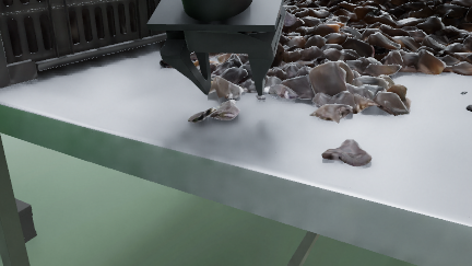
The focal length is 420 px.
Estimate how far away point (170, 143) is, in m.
0.36
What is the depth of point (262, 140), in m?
0.36
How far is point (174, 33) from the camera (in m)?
0.36
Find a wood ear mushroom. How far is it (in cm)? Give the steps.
Location: (224, 112)
Edge pixels: (213, 118), (237, 106)
Size in pixels = sqrt((237 - 213)^2 + (118 - 106)^2) = 27 px
Real size ≈ 2.8 cm
Distance from the camera = focal length * real size / size in pixels = 420 * 2.8 / 27 = 43.6 cm
